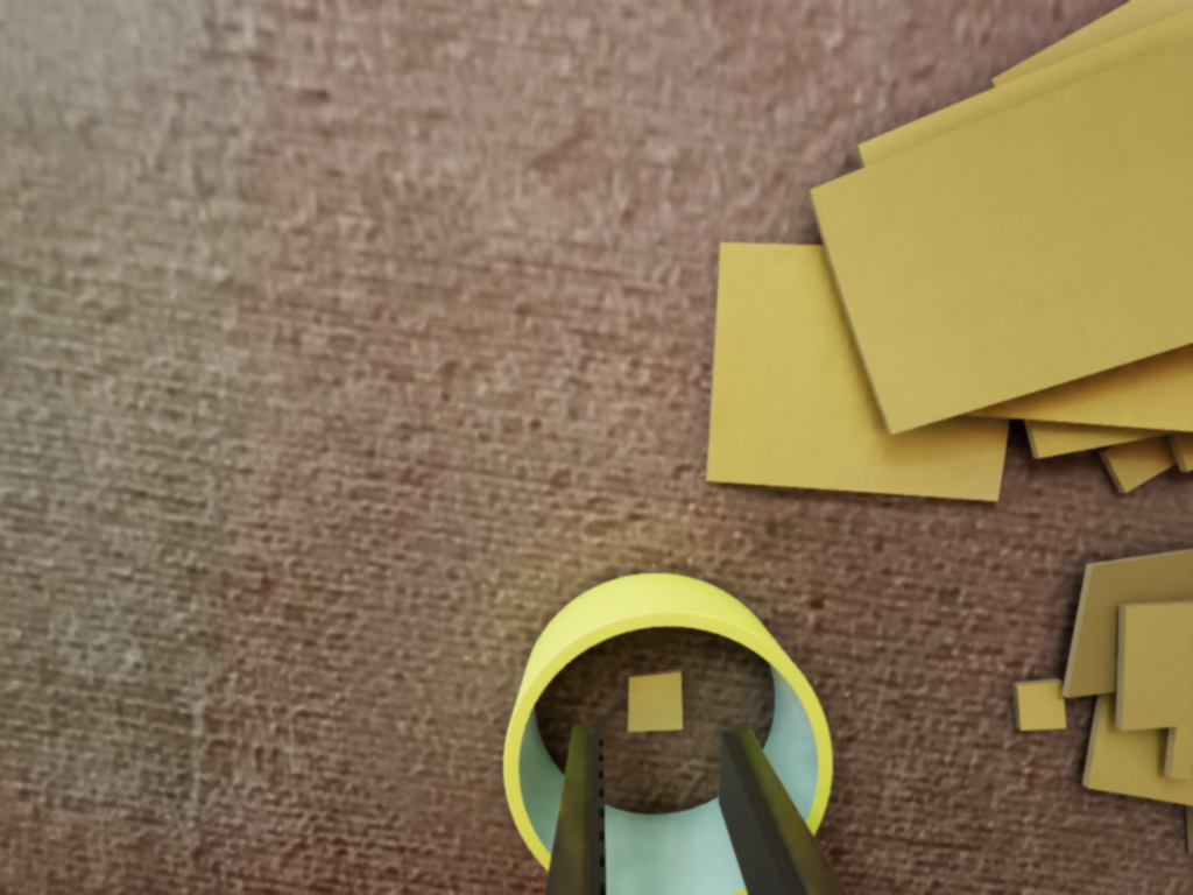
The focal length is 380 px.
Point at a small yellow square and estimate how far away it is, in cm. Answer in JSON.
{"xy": [1044, 702], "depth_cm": 11.7}
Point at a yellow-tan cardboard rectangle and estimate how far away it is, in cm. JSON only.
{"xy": [1089, 645], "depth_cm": 11.3}
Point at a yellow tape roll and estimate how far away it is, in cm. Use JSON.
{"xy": [530, 782], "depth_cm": 10.5}
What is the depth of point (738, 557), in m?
0.118
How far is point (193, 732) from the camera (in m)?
0.123
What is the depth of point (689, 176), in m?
0.111
